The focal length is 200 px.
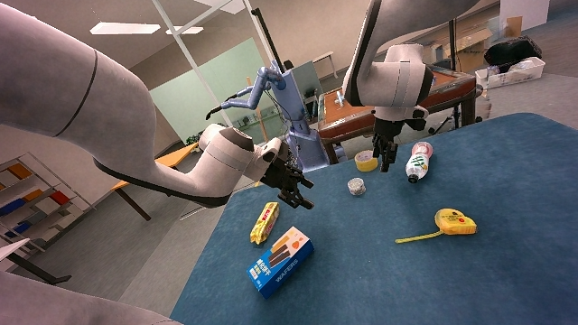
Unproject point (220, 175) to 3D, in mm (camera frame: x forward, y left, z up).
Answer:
(413, 138, -27)

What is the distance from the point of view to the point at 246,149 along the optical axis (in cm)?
42.3

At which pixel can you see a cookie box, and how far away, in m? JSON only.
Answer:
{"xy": [280, 253], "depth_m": 0.666}

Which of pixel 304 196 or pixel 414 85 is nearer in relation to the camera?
pixel 414 85

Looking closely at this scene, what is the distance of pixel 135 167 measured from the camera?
28.5 centimetres

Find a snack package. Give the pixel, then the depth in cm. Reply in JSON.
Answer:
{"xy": [265, 225], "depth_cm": 82.2}

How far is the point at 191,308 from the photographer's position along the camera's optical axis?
694 millimetres

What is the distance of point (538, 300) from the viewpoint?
0.39 metres

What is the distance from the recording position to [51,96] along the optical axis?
186 mm

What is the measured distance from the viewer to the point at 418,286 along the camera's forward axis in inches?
19.09

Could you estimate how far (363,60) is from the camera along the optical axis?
0.38 meters

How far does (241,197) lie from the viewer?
117.3 centimetres

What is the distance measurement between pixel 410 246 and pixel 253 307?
0.49 metres

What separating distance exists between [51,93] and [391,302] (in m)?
0.67

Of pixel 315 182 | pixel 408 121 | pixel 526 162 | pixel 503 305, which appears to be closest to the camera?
pixel 503 305

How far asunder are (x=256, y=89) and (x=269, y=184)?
3.765ft

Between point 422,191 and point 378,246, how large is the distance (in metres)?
0.26

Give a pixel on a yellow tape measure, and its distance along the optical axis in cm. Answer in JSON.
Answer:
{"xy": [456, 223], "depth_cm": 52.9}

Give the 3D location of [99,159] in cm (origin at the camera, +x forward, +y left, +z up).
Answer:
(26.1, 24.2, 0.4)
